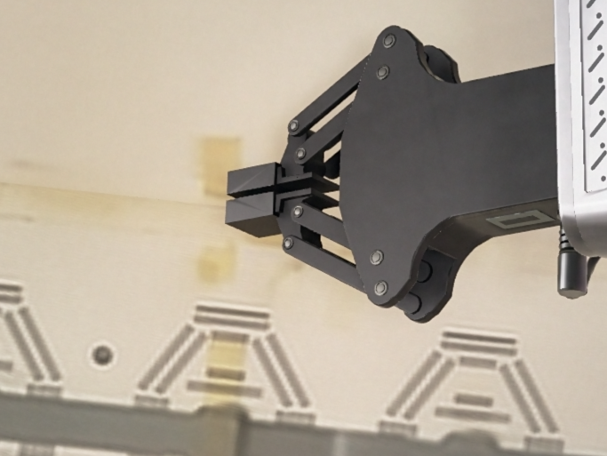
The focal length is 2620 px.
Query: Check whether pixel (566, 244) lies at a greater depth than pixel (97, 233).
Result: No.
Query: camera to pixel (307, 235) distance pls
Use inches. Number only.
Result: 32.6
Query: i need the depth for pixel (112, 342)
Use inches. Number only.
Result: 34.8
Query: i need the depth for pixel (22, 455)
Use inches. Number only.
Result: 34.5
Query: Looking at this photo, what's the depth of pixel (98, 214)? Use inches. Number only.
Result: 35.1
Query: Along the viewing direction, how far away is pixel (331, 301)? Use inches. Number only.
Result: 35.0
